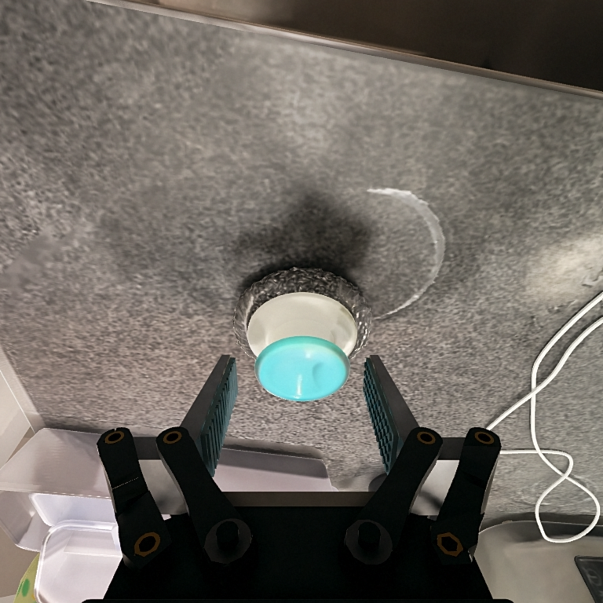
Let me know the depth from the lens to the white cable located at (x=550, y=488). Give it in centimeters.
36.7 cm
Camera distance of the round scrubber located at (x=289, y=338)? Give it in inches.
7.1 in
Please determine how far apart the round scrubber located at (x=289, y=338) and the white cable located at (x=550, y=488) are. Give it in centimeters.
37.2 cm
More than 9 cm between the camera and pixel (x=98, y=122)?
Yes
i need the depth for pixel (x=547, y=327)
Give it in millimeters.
237 mm
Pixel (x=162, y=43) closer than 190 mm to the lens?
Yes
